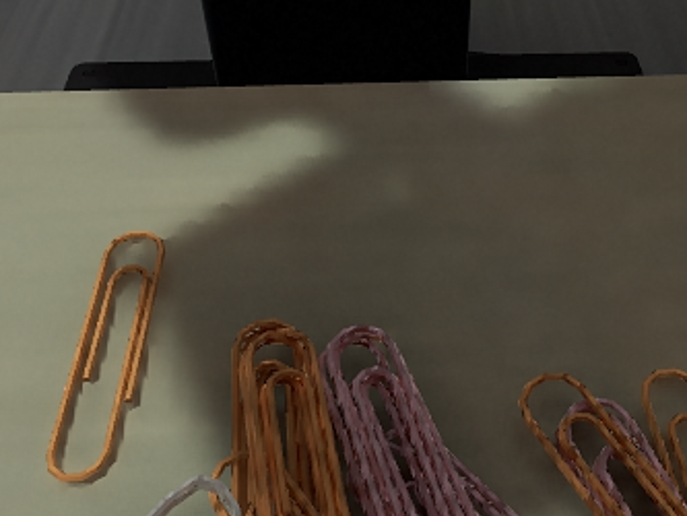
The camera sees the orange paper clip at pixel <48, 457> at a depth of 0.130 m.
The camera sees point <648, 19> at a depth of 1.476 m.
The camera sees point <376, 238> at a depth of 0.157 m.
